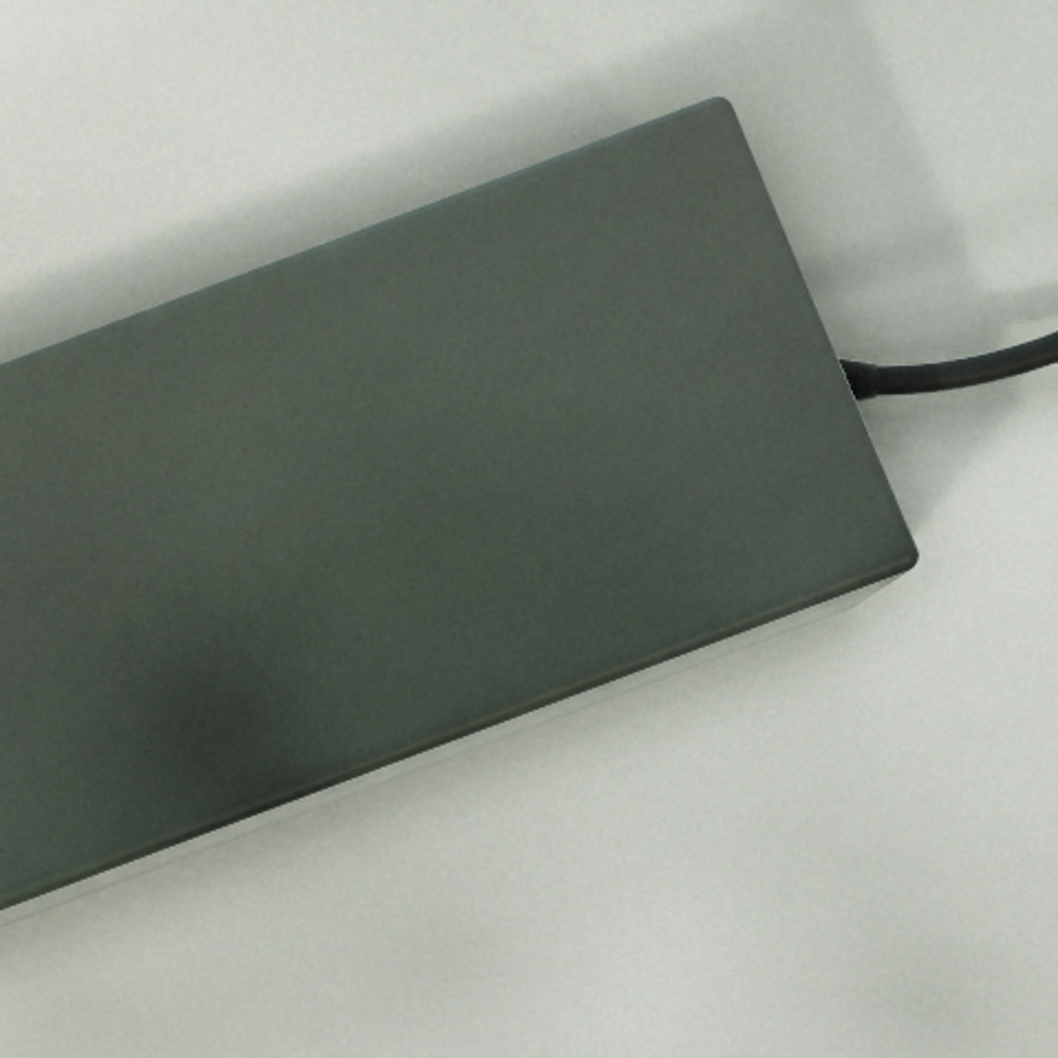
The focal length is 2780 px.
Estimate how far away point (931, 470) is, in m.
0.278
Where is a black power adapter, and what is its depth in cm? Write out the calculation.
Pixel: (142, 578)
Endpoints: (174, 298), (359, 793)
Size in pixels = sqrt((359 - 174)^2 + (793 - 298)^2) = 528 px
Physical size ≈ 4.7 cm
Distance = focal length * physical size / size in pixels = 2780 * 4.7 / 528 = 24.7 cm
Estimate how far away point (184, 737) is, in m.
0.246
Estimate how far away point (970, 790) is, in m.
0.273
